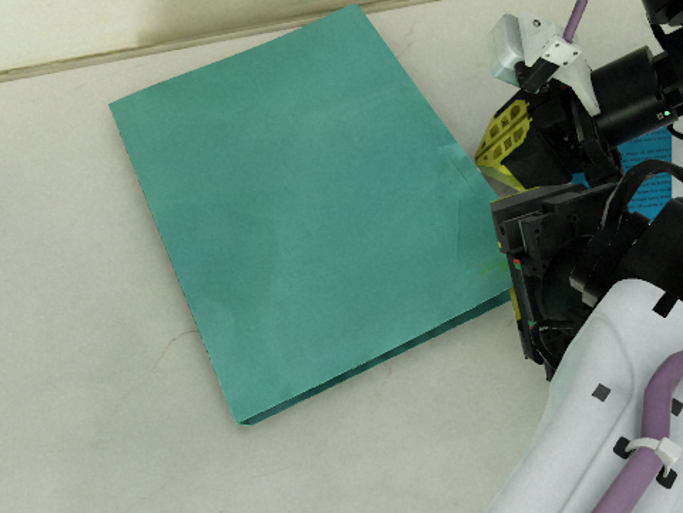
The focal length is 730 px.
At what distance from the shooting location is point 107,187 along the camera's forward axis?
60.6cm

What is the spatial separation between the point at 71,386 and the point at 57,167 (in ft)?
0.667

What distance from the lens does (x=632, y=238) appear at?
25.2 centimetres

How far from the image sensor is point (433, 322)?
19.58 inches

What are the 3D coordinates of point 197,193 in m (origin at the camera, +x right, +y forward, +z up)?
(-0.113, 0.570, 0.050)

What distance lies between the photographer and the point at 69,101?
65.8 centimetres

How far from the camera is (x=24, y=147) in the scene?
0.633 metres

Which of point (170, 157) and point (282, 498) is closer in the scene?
point (282, 498)

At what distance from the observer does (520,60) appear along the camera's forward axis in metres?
0.471

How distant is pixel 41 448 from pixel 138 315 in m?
0.112

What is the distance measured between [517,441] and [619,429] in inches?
12.17

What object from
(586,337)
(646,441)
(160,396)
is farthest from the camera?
(160,396)

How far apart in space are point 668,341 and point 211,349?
353mm

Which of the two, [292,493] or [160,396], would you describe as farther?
[160,396]

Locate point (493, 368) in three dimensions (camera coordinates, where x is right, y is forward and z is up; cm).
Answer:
(10.6, 50.7, -7.8)

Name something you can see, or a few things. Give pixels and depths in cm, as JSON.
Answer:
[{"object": "green rectangular slab", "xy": [295, 184], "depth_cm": 56.4}]

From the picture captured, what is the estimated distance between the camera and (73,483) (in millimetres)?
482

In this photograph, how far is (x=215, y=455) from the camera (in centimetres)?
48.7
